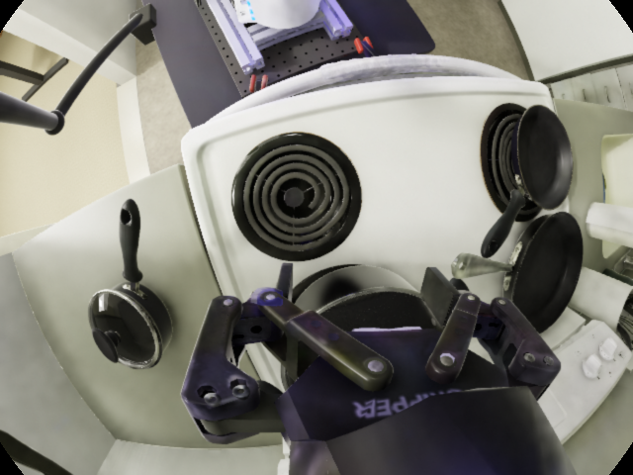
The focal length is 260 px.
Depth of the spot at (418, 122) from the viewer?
Approximately 35.8 cm.
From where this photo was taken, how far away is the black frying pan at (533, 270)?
Approximately 41.4 cm.
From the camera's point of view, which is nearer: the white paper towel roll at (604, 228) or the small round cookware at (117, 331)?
The small round cookware.
